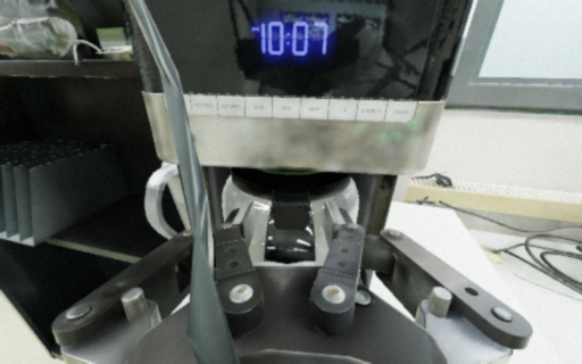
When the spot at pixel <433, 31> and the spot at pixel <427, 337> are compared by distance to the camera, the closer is the spot at pixel <427, 337>.
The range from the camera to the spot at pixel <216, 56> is 5 in.
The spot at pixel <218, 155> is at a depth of 6 in.
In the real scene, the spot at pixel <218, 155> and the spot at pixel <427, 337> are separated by 5 in, point to point.
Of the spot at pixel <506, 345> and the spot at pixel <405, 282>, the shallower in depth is the spot at pixel <506, 345>.
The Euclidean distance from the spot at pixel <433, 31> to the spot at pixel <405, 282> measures 5 in.
